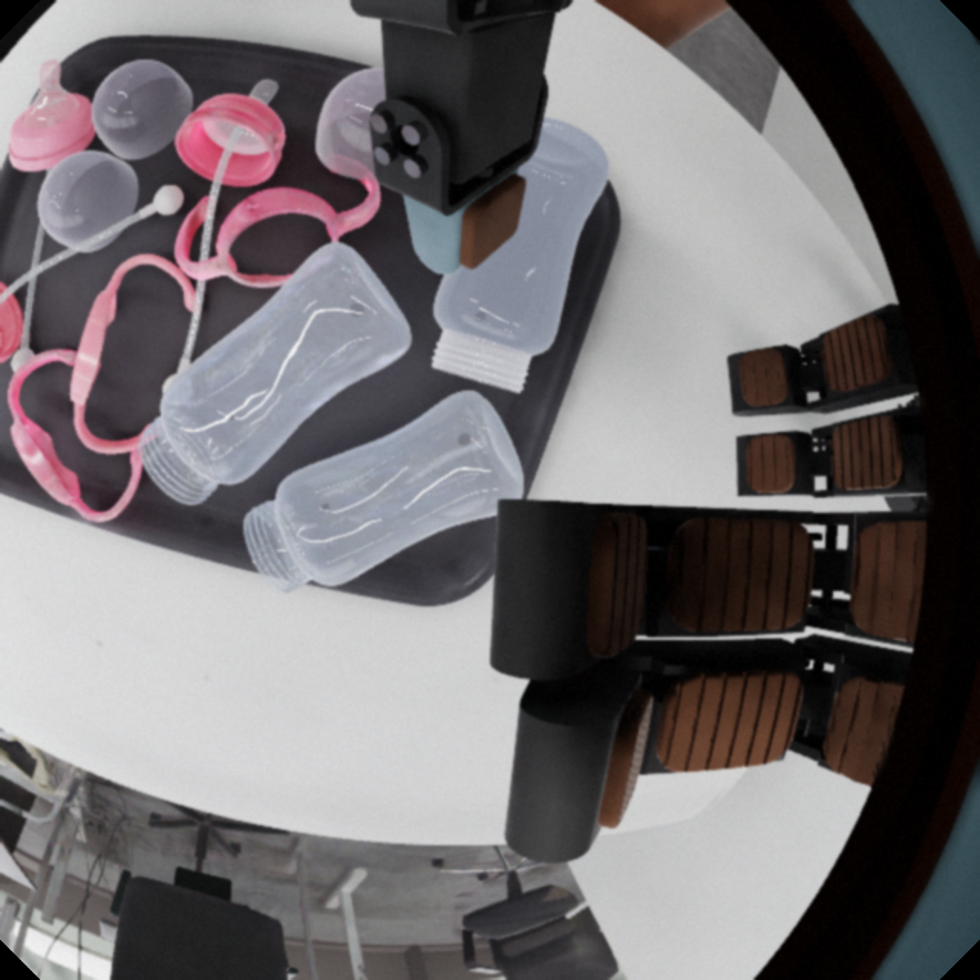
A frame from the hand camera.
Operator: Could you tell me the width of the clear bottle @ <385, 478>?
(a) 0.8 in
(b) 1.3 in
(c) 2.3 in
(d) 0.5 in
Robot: (c)
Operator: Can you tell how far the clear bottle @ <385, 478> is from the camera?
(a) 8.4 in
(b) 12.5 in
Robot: (a)
